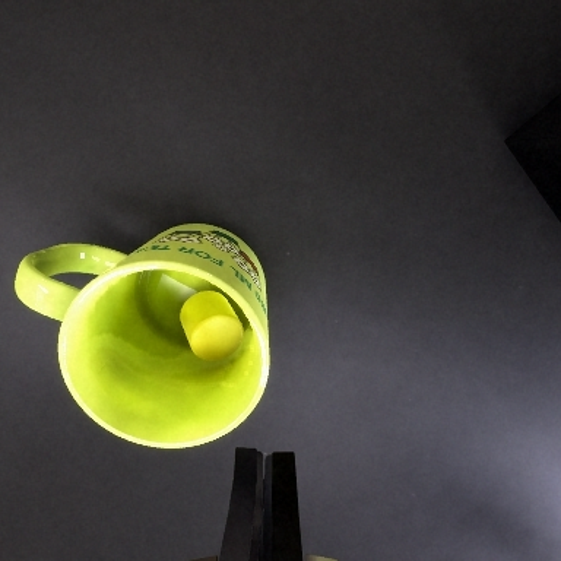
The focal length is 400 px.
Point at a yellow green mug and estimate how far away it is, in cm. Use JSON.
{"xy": [170, 395], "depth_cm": 20.4}
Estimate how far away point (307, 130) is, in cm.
22.8
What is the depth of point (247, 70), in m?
0.218
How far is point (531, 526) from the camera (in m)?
0.318
